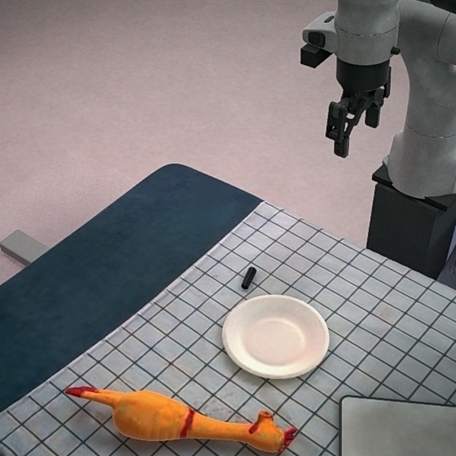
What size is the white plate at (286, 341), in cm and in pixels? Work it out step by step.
Real size: about 17.8 cm
Edge pixels: (221, 336), (329, 336)
Size in pixels = 329 - 221 = 108 px
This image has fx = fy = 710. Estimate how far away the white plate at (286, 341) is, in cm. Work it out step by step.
Distance = focal length * real size / size in pixels = 710 * 17.8 / 108 = 117.0 cm
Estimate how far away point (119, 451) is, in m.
1.049
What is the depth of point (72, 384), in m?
1.141
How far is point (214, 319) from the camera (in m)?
1.229
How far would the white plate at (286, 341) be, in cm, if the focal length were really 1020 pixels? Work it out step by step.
Distance = focal length * real size / size in pixels = 1020 * 17.8 / 108 = 168.1 cm
